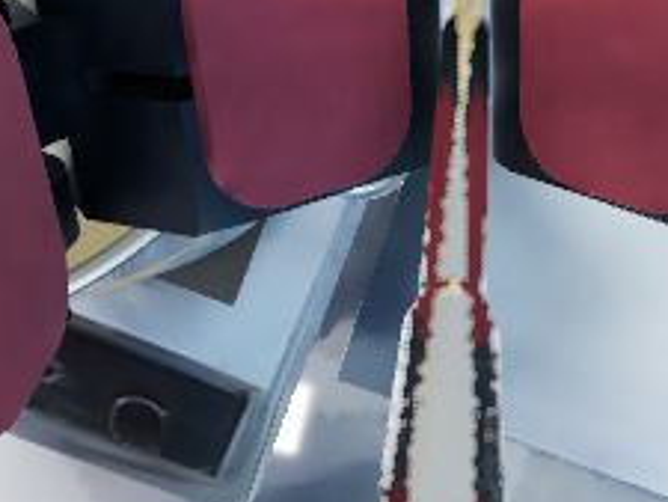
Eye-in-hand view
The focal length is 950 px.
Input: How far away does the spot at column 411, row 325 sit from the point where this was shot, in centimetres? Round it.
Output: It's 8 centimetres away.
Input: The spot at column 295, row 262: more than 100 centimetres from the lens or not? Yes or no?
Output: No
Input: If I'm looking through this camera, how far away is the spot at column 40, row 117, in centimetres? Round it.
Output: Its depth is about 12 centimetres.
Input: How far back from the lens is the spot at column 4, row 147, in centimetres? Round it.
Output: Roughly 9 centimetres from the viewpoint.
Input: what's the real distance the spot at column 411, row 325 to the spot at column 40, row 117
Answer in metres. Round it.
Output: Somewhere around 0.06 metres.
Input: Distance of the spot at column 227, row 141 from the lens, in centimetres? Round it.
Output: About 12 centimetres from the camera.
